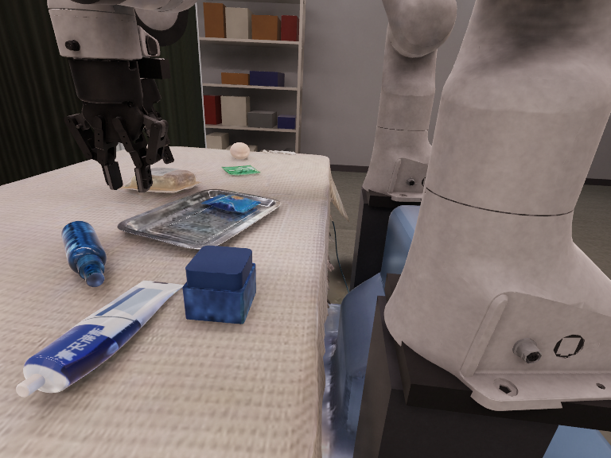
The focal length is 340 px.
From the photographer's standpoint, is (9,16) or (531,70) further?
(9,16)

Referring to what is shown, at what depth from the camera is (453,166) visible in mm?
247

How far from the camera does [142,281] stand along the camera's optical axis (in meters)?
0.410

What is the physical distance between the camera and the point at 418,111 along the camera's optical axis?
0.676 meters

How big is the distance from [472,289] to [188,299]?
0.858 feet

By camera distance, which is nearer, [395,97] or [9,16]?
[395,97]

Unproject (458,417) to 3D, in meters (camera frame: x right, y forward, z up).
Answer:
(0.132, 0.289, -0.163)

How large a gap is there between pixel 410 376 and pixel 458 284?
0.083 meters

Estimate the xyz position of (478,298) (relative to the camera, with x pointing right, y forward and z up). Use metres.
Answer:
(0.128, 0.248, -0.051)

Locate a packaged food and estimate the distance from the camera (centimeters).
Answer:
(177, 178), 72.8 centimeters

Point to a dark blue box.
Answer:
[223,300]

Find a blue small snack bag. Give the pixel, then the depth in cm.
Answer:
(222, 199), 64.7 cm

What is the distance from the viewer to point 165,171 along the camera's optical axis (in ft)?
2.451

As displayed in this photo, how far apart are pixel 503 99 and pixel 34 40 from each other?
145.7cm

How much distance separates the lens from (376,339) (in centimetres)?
39.0

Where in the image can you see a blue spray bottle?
[87, 245]

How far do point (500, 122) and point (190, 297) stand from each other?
1.005 ft

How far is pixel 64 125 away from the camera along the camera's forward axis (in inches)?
48.89

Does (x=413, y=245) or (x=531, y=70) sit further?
(x=413, y=245)

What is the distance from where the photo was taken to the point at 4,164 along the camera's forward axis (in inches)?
42.93

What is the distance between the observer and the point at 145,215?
577 millimetres
